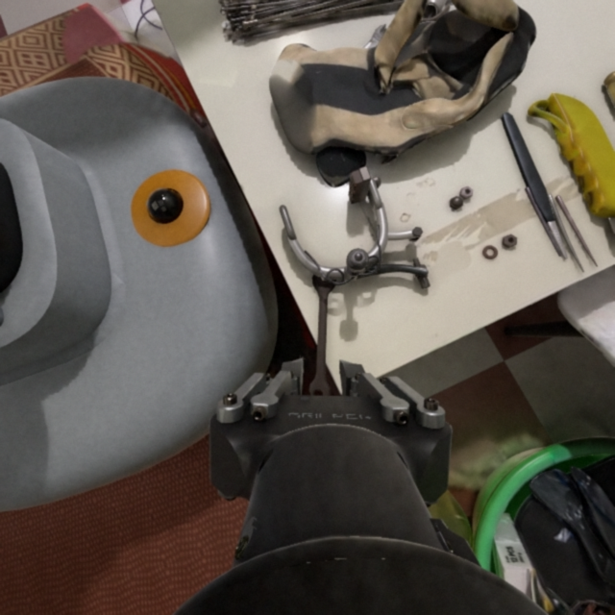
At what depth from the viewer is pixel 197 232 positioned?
339 millimetres

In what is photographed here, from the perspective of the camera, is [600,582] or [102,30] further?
[102,30]

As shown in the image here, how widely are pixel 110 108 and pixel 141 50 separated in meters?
0.55

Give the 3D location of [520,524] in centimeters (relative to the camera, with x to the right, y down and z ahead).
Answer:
(33.0, 33.6, 45.7)

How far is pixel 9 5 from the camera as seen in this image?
0.80 m

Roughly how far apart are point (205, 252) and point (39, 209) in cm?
14.9

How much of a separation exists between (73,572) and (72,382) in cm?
53.6

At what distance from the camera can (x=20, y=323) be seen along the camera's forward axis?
0.26 meters

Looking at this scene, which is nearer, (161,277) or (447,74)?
(447,74)

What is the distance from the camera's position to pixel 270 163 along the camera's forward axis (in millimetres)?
294

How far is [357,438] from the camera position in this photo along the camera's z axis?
8.0 centimetres

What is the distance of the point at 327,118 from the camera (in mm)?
264

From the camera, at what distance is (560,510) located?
428mm

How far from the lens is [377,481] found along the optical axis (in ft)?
0.21

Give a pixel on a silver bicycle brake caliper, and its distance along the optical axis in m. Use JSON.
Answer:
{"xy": [360, 269], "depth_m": 0.207}

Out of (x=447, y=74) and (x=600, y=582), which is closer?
(x=447, y=74)

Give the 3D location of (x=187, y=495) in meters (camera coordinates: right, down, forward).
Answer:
(-0.226, 0.355, 0.556)

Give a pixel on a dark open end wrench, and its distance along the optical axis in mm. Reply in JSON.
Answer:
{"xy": [323, 314], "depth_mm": 265}

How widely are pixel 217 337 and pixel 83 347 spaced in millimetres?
145
